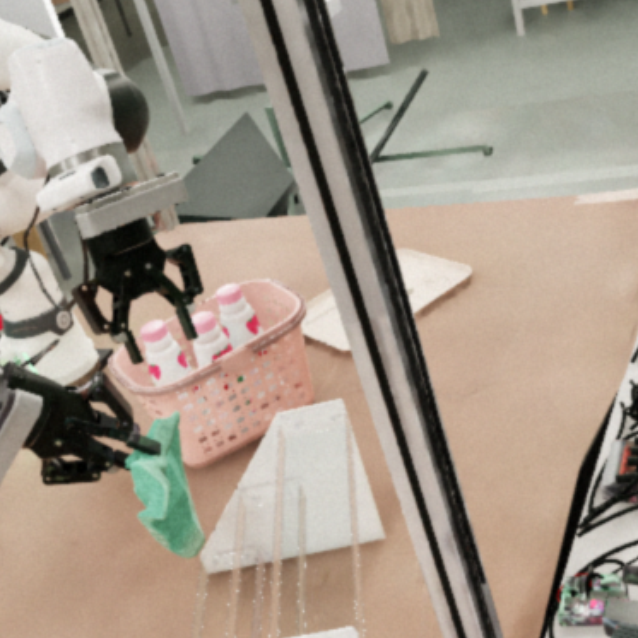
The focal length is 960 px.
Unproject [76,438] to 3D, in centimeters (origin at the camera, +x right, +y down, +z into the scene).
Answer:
(-24.6, 12.1, 96.0)

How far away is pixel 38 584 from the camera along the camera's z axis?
51.30 inches

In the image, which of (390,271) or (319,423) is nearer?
(390,271)

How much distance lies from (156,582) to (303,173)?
0.77 m

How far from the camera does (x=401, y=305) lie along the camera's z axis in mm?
713

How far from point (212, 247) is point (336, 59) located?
157.8cm

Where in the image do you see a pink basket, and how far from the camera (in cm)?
(194,454), 141.5 cm

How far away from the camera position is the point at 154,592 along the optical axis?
122.7cm

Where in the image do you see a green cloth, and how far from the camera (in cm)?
(158, 488), 95.9 cm

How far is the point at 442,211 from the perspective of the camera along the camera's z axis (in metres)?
2.00

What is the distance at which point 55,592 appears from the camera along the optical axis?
1.28 m

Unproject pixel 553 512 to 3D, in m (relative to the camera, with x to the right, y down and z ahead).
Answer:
(0.282, 0.233, 1.165)

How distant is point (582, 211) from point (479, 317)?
382 millimetres

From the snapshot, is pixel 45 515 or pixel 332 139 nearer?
pixel 332 139

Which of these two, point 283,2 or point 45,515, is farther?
point 45,515

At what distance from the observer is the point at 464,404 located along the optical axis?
55.12 inches

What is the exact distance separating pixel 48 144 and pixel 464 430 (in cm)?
68.7

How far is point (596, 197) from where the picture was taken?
1.86 m

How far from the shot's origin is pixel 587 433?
4.178 ft
